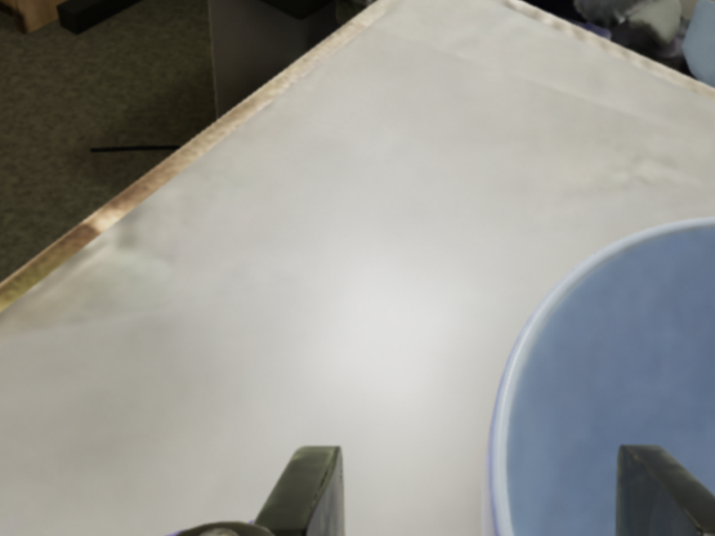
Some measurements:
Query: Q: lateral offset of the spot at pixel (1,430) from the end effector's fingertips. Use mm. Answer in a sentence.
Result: The lateral offset of the spot at pixel (1,430) from the gripper fingertips is 119 millimetres left.
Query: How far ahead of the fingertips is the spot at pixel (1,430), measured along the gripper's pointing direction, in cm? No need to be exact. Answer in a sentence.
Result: Along the gripper's pointing direction, the spot at pixel (1,430) lies ahead of the fingertips by 8 centimetres.
